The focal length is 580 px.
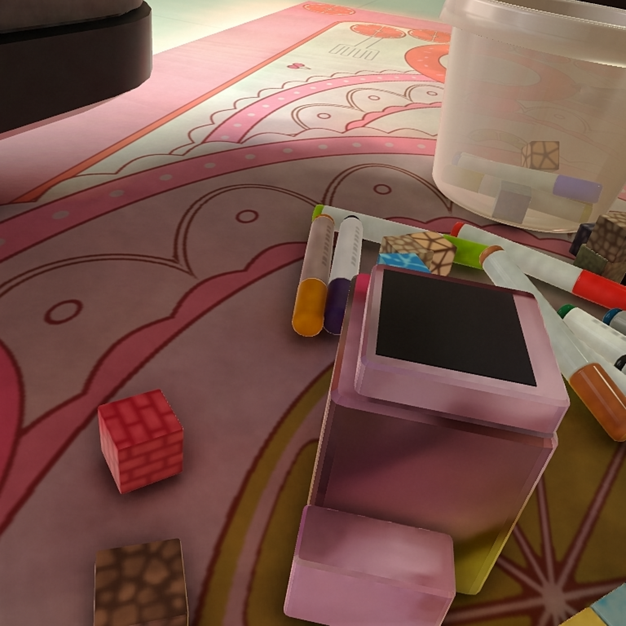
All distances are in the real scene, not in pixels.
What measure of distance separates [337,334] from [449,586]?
133 mm

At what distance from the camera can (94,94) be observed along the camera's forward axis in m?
0.34

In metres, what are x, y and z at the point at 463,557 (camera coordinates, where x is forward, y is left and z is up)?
(0.155, -0.040, -0.065)

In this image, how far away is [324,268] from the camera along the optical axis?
27.8cm

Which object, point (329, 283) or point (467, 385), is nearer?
point (467, 385)

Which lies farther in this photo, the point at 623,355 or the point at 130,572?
the point at 623,355

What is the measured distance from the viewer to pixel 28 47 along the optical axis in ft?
0.95

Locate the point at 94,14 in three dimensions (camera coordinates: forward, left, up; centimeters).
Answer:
(33.2, 12.4, 17.1)

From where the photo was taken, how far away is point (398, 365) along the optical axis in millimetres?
126

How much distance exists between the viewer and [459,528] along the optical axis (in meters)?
0.15

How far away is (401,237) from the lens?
0.990 ft

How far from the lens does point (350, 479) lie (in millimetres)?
145

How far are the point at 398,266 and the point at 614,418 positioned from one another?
4.37 inches

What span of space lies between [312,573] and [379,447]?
3.4cm

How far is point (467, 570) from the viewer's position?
0.16 metres

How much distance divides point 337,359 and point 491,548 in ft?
0.21

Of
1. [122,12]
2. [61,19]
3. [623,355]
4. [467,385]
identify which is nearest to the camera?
[467,385]

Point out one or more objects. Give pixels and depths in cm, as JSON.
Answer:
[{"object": "pink toy box", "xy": [446, 436], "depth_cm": 13.2}, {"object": "amber-capped marker", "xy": [308, 322], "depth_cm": 24.7}, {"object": "red brick pattern block", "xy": [143, 456], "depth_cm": 17.1}]
